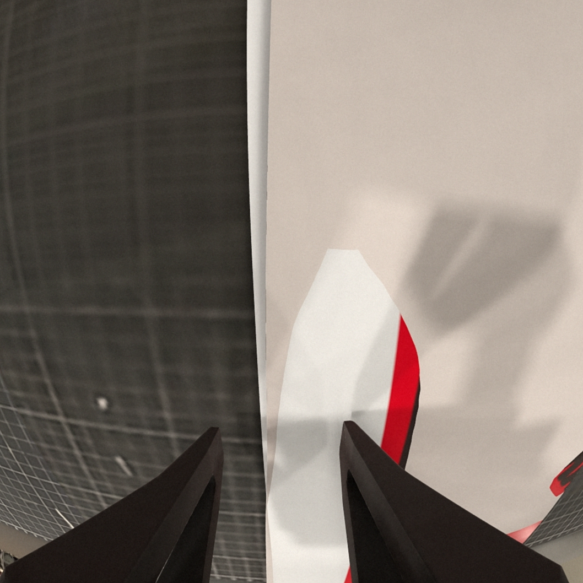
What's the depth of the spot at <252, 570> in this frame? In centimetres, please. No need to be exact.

16cm

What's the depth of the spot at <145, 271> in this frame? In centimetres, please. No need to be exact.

9cm

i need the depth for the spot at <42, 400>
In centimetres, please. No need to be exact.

11cm

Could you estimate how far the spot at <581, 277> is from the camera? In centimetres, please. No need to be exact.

9cm

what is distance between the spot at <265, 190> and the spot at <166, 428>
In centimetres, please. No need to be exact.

9cm

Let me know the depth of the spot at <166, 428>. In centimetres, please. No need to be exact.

12cm

